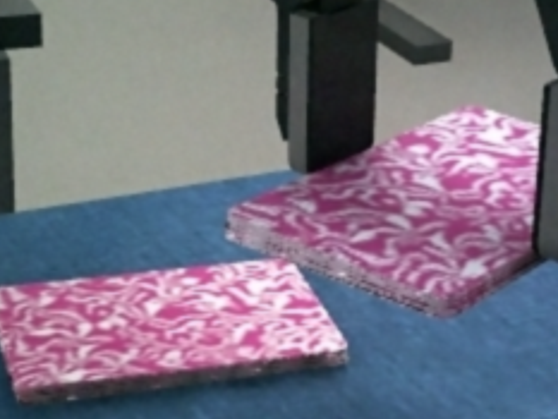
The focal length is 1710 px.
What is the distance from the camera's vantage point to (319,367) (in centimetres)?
45.8

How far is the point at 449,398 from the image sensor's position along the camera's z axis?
17.51 inches

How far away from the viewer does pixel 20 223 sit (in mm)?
532

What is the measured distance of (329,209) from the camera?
1.151 feet

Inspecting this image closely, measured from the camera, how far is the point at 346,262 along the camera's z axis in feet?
1.079

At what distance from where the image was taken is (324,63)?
1.181 ft

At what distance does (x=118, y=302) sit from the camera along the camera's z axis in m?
0.475

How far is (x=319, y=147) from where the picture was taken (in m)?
0.367
